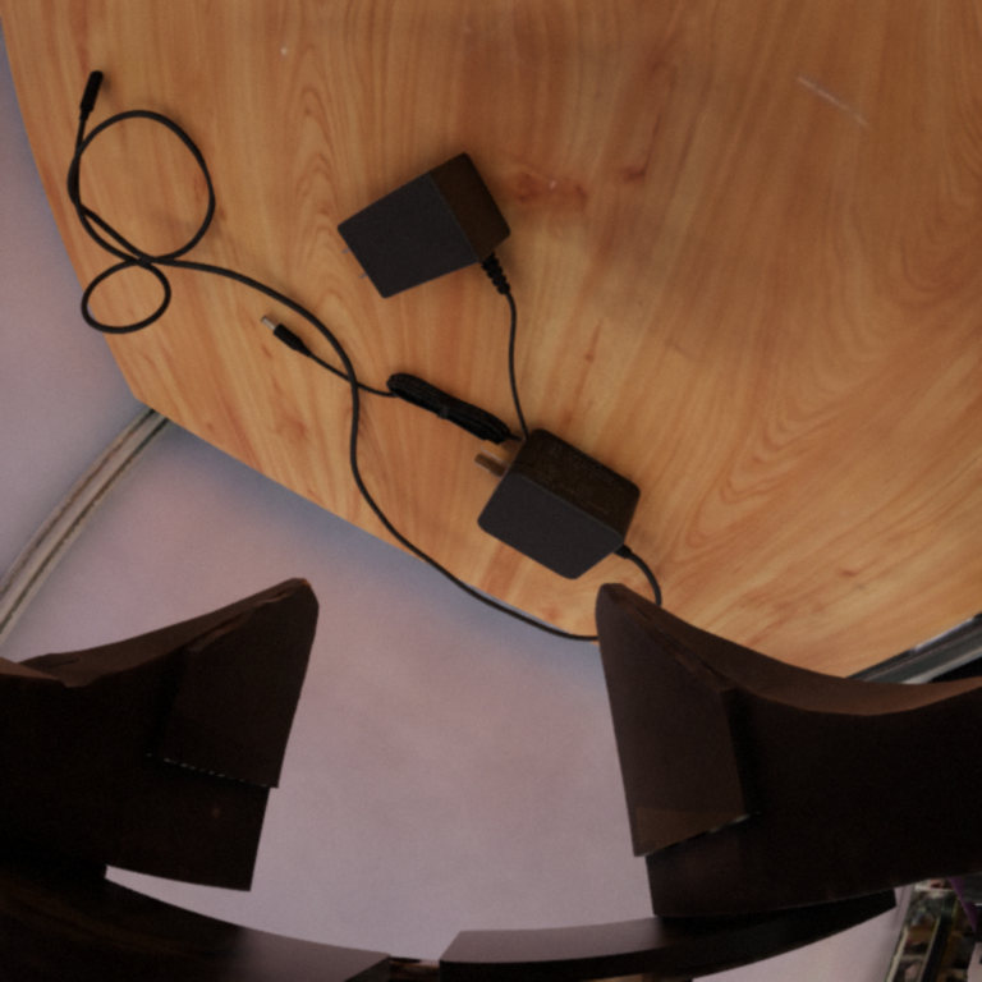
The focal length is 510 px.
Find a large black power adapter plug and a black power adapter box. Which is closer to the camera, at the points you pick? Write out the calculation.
Large black power adapter plug: pixel (595, 521), depth ~ 22.0 cm
Black power adapter box: pixel (382, 233), depth ~ 15.6 cm
Comparison: 15.6 < 22.0
Answer: black power adapter box
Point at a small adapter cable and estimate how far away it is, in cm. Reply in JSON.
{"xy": [426, 397], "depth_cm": 24.5}
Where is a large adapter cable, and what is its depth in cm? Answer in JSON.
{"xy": [170, 261], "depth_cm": 20.7}
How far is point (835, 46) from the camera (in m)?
0.07
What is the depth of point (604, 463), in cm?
23.6
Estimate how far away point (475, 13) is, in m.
0.10
